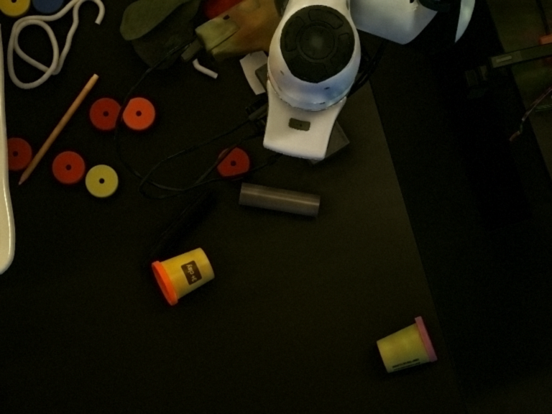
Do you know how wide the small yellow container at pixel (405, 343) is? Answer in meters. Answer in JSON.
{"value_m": 0.05}
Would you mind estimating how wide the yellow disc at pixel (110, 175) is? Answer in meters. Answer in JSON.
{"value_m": 0.04}
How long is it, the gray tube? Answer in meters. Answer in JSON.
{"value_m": 0.09}
